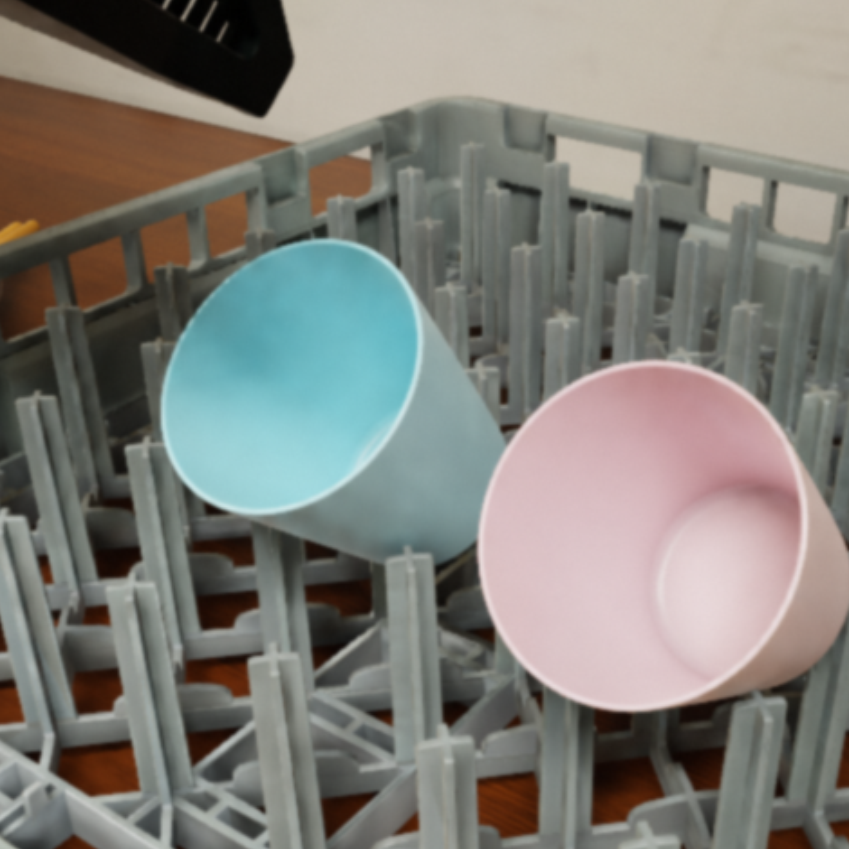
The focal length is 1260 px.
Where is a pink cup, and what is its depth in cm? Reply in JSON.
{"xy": [602, 539], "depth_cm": 33.0}
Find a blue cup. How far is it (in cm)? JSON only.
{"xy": [354, 401], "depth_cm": 39.0}
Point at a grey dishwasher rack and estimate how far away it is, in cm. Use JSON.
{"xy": [465, 179], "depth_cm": 67.4}
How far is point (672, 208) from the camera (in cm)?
67.4
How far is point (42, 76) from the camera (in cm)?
111.3
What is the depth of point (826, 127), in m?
0.753
